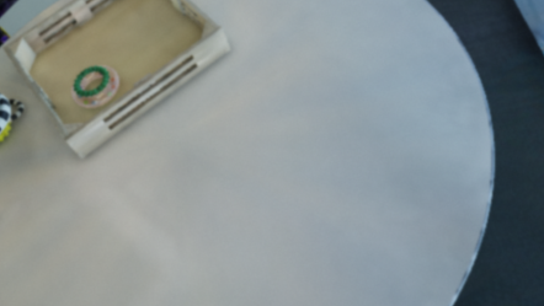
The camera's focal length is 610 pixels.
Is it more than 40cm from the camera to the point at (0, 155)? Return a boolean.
true
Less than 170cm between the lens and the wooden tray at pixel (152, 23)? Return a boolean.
true
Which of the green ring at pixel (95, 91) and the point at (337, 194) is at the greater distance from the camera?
green ring at pixel (95, 91)
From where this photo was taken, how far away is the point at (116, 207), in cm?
88.7
